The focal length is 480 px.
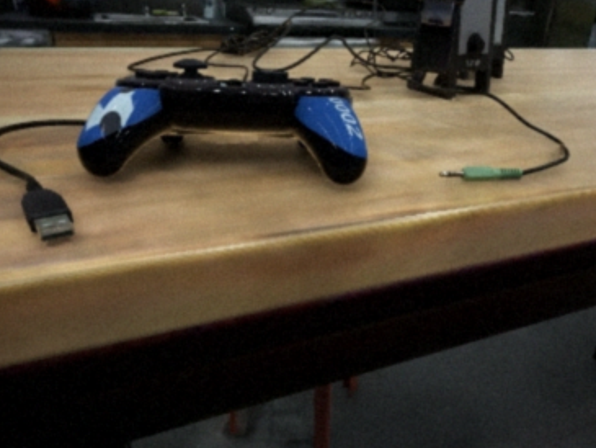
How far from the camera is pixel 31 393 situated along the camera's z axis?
8.88 inches

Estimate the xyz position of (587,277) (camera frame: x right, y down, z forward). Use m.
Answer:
(0.213, 0.039, 0.338)

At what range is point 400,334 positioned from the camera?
0.294 metres

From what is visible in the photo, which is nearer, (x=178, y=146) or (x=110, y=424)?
(x=110, y=424)

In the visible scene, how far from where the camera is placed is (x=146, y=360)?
0.238m

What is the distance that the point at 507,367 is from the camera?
4.912 feet

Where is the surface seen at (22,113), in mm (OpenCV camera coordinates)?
(-203, -82, 378)

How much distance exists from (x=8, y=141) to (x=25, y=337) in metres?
0.177

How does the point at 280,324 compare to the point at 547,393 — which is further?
the point at 547,393

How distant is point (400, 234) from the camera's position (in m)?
0.233

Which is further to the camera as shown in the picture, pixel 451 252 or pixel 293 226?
pixel 451 252

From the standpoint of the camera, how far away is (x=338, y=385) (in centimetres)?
143.8

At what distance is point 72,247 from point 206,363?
0.090m

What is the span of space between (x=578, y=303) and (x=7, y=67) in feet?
1.943

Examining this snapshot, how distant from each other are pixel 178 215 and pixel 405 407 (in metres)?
1.294

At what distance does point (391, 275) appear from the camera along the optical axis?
243 millimetres

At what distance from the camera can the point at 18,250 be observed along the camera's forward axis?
200 millimetres
